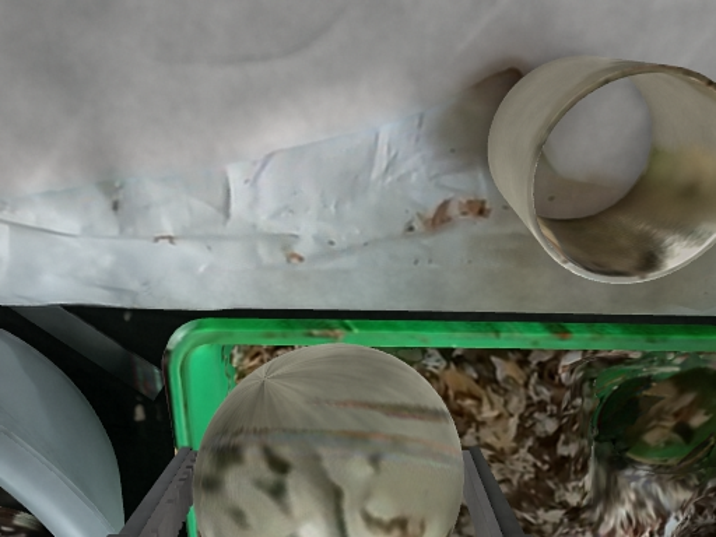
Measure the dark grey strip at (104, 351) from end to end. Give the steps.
Physical span ≈ 9.7 cm
Edges: (35, 306), (161, 388)
Span in pixels = sqrt((161 - 35)^2 + (388 - 306)^2) = 150 px
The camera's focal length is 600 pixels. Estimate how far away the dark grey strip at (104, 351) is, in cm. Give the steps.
Depth = focal length * physical span / span in pixels = 600 * 9.7 / 150 = 38.8 cm
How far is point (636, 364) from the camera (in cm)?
39.7
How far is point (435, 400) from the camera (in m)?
0.187
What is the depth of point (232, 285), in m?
0.378
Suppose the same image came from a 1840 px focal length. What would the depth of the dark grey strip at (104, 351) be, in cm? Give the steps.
Depth = focal length * physical span / span in pixels = 1840 * 9.7 / 150 = 119.0 cm
